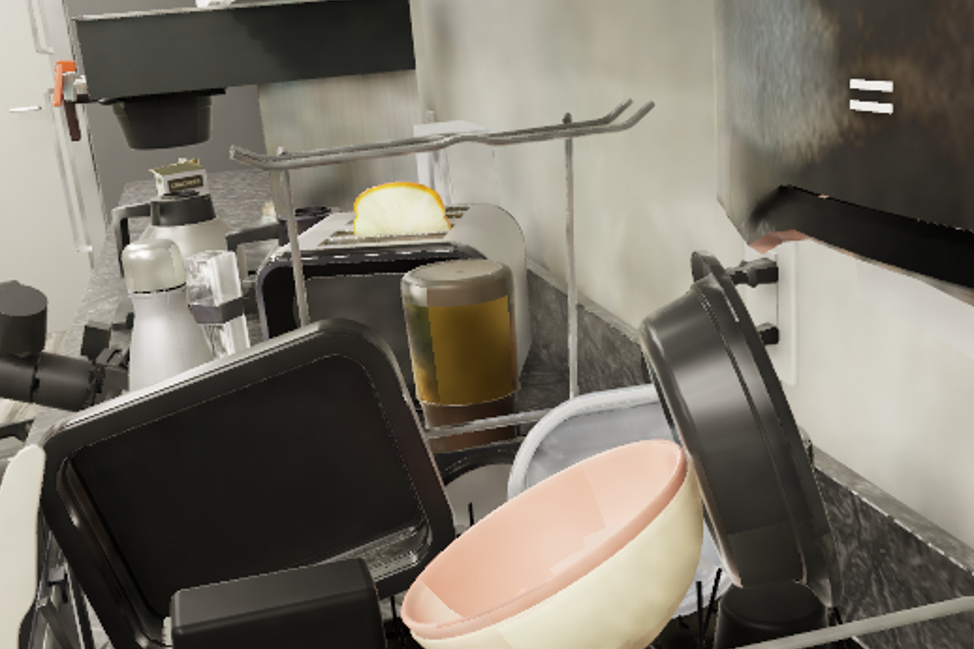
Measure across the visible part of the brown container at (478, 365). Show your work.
Physical size ≈ 8.8 cm
Opposite edges: (411, 365), (518, 354)
Apparent size = √((518 − 411)² + (365 − 354)²) = 108 px
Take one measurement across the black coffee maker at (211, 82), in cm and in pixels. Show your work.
Physical size ≈ 53.7 cm
Opposite edges: (52, 95), (415, 66)
Apparent size = √((415 − 52)² + (95 − 66)²) = 364 px
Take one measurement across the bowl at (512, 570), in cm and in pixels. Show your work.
Physical size ≈ 14.7 cm
Opposite edges: (404, 624), (684, 456)
Apparent size = √((684 − 404)² + (624 − 456)²) = 327 px
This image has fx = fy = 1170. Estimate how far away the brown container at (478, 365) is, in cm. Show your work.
Distance = focal length × physical size / apparent size = 1170 × 8.8 / 108 = 95.3 cm
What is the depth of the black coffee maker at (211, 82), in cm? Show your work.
Distance = focal length × physical size / apparent size = 1170 × 53.7 / 364 = 172.6 cm
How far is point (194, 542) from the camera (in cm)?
65.6
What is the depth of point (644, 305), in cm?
108.7
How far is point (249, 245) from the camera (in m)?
2.309
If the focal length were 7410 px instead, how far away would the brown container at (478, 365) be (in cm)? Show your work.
Distance = focal length × physical size / apparent size = 7410 × 8.8 / 108 = 603.8 cm
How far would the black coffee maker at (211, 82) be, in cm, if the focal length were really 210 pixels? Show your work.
Distance = focal length × physical size / apparent size = 210 × 53.7 / 364 = 31.0 cm
